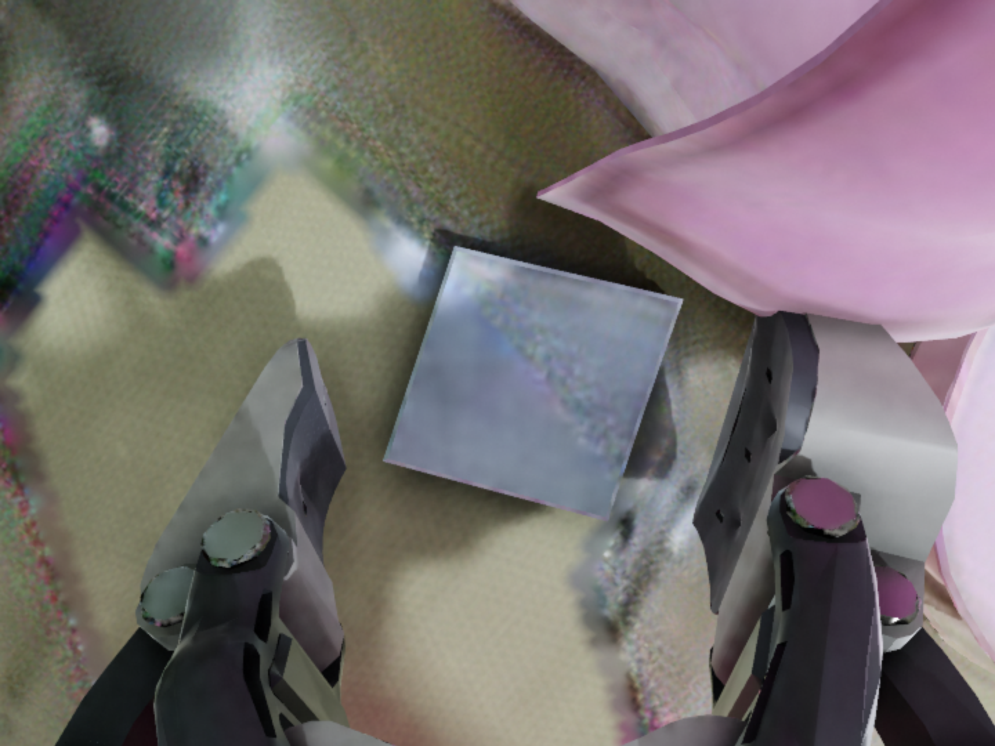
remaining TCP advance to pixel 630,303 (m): 0.015
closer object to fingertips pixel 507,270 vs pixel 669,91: pixel 507,270
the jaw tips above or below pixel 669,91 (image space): below
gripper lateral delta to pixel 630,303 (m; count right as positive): +0.022
